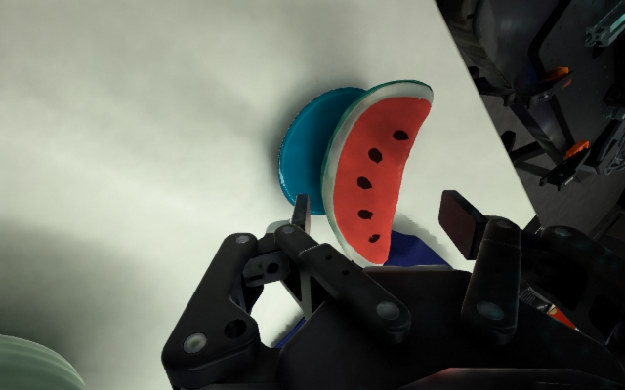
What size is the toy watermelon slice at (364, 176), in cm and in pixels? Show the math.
Actual size: about 11.7 cm
Endpoints: (343, 249), (392, 81)
Size in the image = sqrt((392 - 343)^2 + (249 - 81)^2) = 175 px
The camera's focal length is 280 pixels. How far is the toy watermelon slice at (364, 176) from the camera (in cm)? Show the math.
Depth = focal length * actual size / size in the image = 280 * 11.7 / 175 = 18.7 cm
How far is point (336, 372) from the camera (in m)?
0.065
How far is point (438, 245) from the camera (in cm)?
34.8
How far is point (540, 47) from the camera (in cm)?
32.4
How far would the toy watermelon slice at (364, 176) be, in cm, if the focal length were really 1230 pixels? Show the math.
Depth = focal length * actual size / size in the image = 1230 * 11.7 / 175 = 82.2 cm
